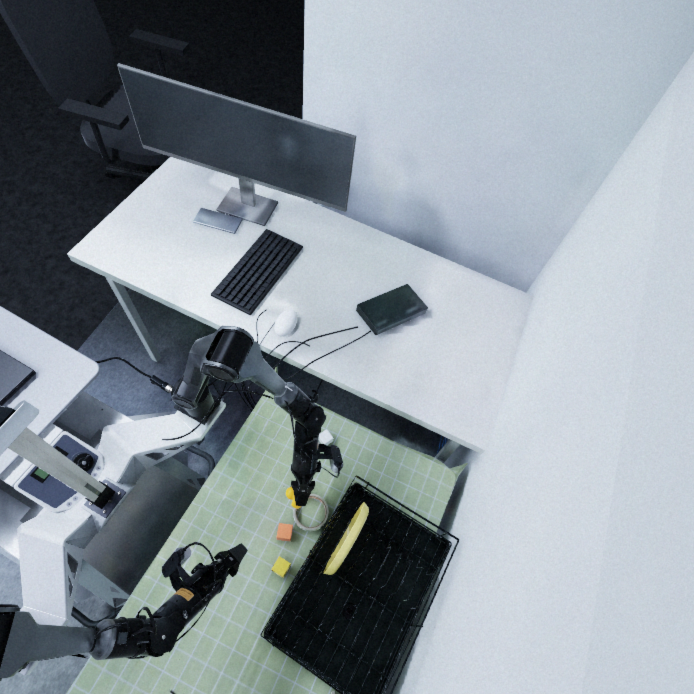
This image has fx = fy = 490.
From the look of it, the screen near [326, 178] is 147 centimeters from the camera.
Relative to the camera, the yellow plate near [331, 565] sits at a depth of 108 centimeters.
The distance from the point at [402, 283] to the screen near [326, 178] is 41 centimeters.
